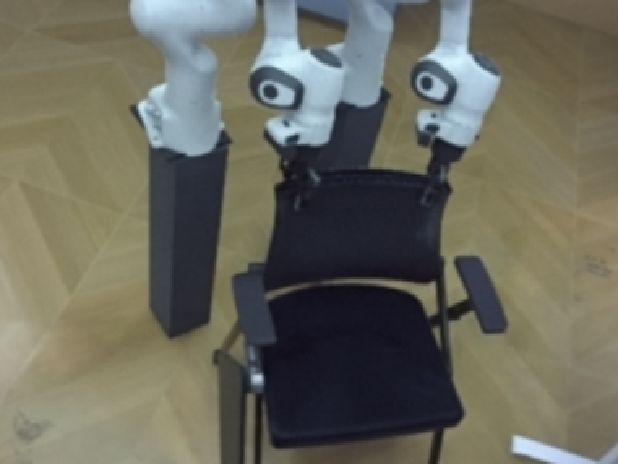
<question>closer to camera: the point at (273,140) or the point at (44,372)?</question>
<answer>The point at (273,140).</answer>
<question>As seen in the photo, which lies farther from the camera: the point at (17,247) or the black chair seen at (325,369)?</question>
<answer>The point at (17,247).</answer>
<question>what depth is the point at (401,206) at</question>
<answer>About 1.68 meters.</answer>
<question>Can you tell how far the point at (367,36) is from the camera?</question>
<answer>About 1.81 meters.</answer>
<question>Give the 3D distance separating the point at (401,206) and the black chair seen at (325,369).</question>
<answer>About 0.42 meters.</answer>
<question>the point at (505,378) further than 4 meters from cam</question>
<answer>No.</answer>
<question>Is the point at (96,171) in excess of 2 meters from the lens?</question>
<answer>Yes.</answer>
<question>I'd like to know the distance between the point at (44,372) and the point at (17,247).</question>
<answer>About 0.49 meters.</answer>
